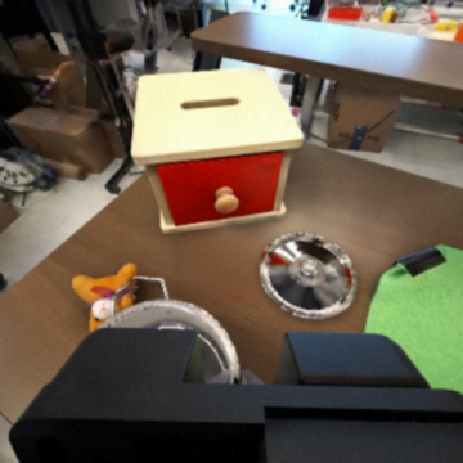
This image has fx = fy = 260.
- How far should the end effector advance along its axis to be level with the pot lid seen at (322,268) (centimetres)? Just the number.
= 12.9
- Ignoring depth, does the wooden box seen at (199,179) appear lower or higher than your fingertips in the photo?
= higher
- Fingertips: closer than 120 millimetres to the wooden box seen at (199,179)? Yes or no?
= no
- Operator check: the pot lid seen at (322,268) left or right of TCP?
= right
